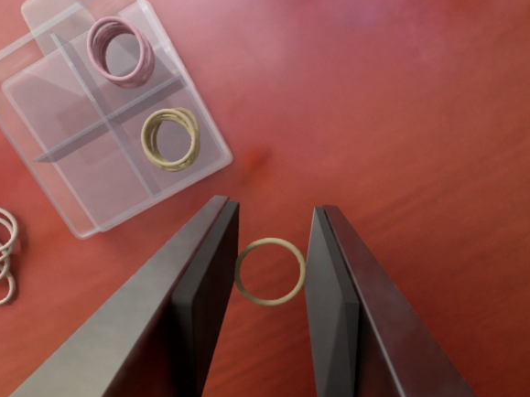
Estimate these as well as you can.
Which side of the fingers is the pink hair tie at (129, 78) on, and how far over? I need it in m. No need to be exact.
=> 0.05m left, more or less.
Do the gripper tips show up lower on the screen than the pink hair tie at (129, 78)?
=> Yes.
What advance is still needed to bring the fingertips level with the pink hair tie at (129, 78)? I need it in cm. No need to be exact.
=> 3cm more.
